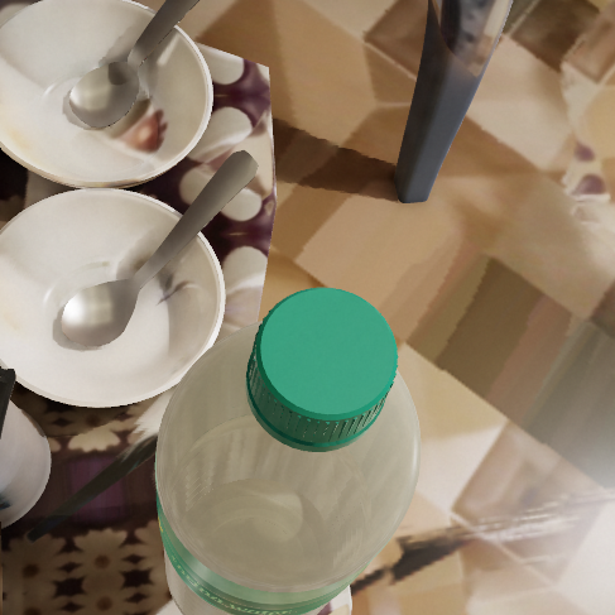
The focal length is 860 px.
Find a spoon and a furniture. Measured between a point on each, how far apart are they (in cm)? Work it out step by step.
Spoon: at (90, 322), depth ~ 43.0 cm
Furniture: at (459, 25), depth ~ 73.7 cm
Offset in the image plane ~ 34.8 cm
Depth offset = 73.7 - 43.0 = 30.7 cm
Straight-line distance = sqrt(offset in the image plane**2 + depth offset**2) = sqrt(34.8**2 + 30.7**2) = 46.4 cm
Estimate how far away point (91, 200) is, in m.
0.424
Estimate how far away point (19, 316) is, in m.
0.416
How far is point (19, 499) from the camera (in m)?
0.388
